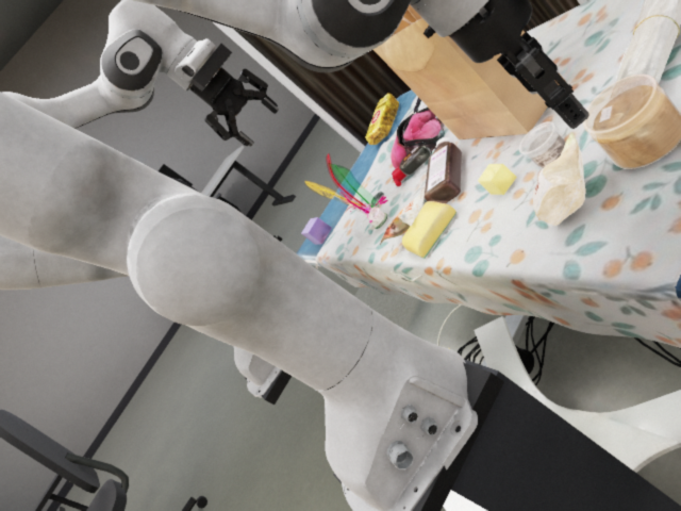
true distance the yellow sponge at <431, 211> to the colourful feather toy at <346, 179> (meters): 0.234
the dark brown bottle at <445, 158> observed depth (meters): 0.887
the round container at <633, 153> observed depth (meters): 0.543
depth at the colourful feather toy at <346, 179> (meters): 0.994
